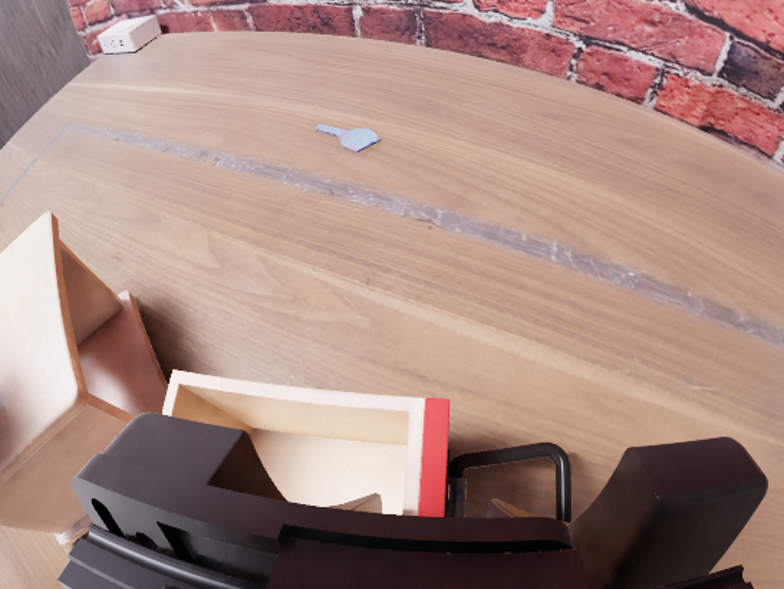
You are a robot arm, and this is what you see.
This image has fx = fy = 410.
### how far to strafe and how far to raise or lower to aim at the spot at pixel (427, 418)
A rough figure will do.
0 cm to the left and 3 cm up

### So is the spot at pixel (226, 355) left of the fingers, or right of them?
left

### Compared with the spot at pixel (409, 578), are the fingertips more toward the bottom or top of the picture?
top

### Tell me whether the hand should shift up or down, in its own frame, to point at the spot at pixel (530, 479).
down

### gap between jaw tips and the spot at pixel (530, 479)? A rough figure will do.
around 9 cm

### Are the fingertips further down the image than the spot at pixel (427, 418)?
yes

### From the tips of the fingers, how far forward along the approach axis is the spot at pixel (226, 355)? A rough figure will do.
around 11 cm

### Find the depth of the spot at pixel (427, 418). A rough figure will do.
around 15 cm

